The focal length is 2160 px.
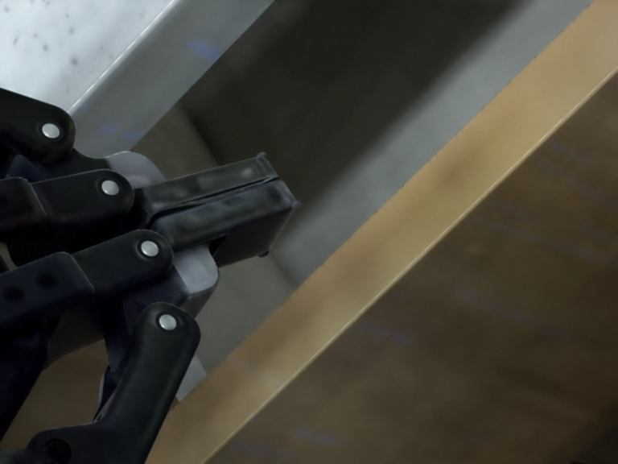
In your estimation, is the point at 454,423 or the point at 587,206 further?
the point at 454,423

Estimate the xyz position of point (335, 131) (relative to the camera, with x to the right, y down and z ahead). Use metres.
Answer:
(0.009, -0.033, 0.706)

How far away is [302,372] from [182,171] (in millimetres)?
175

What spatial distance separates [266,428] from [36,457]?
0.419ft

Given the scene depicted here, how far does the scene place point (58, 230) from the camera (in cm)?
47.4

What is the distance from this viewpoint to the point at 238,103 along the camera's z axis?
2.403 ft

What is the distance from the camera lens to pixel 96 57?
0.552 m

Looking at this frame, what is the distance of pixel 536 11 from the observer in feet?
2.199

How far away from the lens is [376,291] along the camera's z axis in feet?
1.747

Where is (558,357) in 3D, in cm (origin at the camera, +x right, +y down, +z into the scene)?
(7.0, 3.5, 60.4)

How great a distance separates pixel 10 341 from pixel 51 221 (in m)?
0.032

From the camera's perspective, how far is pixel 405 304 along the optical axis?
1.774 feet

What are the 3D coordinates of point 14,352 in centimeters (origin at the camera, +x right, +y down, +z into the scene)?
(-6.2, 2.5, 45.0)

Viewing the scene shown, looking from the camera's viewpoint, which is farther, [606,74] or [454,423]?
[454,423]

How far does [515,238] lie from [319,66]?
18.8cm

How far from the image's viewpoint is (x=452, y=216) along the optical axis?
1.719ft

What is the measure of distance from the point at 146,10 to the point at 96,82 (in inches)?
0.89

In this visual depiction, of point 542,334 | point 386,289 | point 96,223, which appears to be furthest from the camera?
point 542,334

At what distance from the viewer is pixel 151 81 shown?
56.0 cm

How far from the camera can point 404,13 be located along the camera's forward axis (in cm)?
70.0

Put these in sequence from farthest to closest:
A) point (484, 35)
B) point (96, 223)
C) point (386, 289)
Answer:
point (484, 35), point (386, 289), point (96, 223)

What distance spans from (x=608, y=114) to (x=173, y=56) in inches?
4.52

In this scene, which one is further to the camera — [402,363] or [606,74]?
[402,363]
